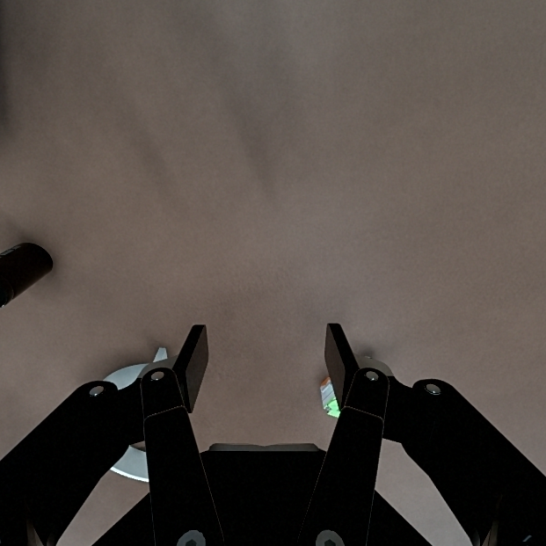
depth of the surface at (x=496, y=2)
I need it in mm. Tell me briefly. Roughly 163 millimeters from the viewpoint.
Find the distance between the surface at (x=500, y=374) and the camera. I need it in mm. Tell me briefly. Roughly 293 millimeters from the viewpoint.
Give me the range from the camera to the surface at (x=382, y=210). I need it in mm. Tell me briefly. Depth: 211 millimeters.
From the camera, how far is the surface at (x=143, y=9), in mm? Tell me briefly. Close to 158 millimeters.
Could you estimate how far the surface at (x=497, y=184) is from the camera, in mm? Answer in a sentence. The depth is 206 millimeters.
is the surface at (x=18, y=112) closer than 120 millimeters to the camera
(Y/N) N
